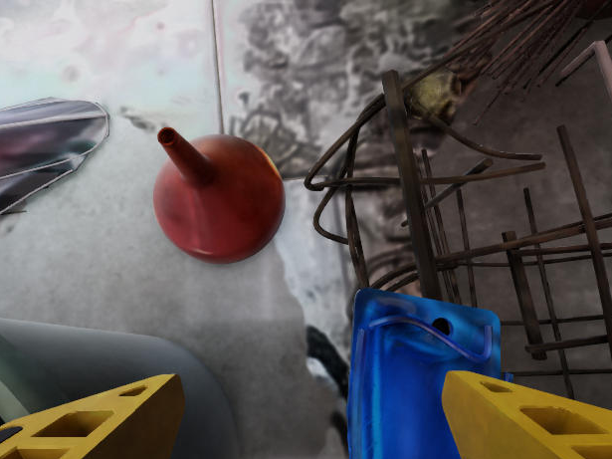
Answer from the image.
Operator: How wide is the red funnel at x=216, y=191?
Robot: 144 millimeters
